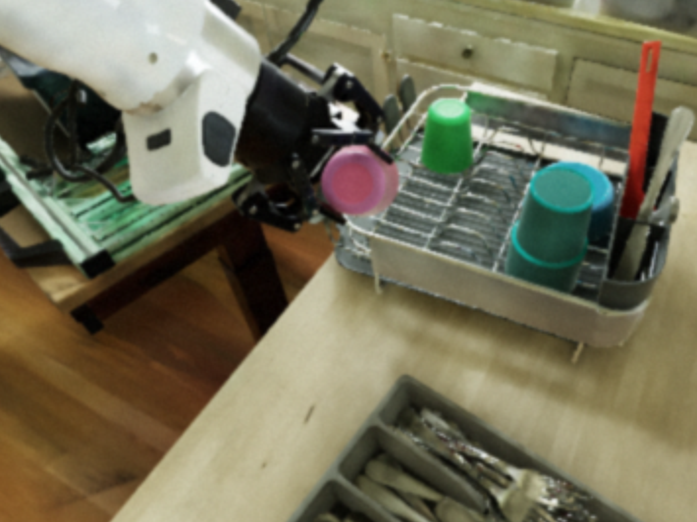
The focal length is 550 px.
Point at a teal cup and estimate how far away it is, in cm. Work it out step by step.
Position in the image: (560, 218)
Endpoints: (520, 216), (586, 236)
Size in the image = sqrt((586 - 520)**2 + (236 - 216)**2) = 69 px
Actual size ~ 7.1 cm
Distance = focal length * actual size / size in the image = 550 * 7.1 / 69 = 56.6 cm
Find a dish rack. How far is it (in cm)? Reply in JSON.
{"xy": [550, 120], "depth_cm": 78.6}
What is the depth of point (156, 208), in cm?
86.3
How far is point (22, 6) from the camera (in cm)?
25.5
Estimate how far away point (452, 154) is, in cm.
75.2
